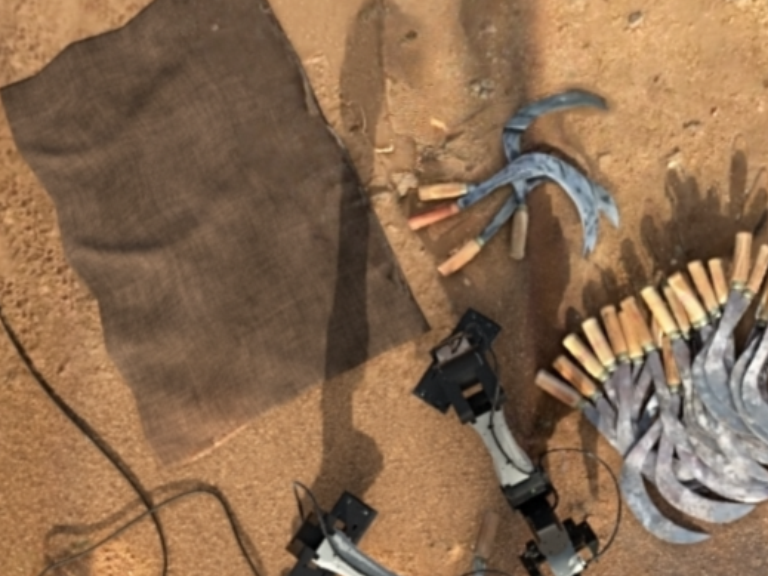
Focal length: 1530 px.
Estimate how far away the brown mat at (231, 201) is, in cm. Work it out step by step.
Physical size ≈ 62.9 cm
Endpoints: (77, 274), (345, 148)
Size in pixels = √((345 − 77)² + (274 − 148)²) = 296 px
Depth = focal length × physical size / size in pixels = 1530 × 62.9 / 296 = 325.1 cm
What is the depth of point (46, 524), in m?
3.105
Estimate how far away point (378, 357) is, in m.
3.119
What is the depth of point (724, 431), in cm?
294.7
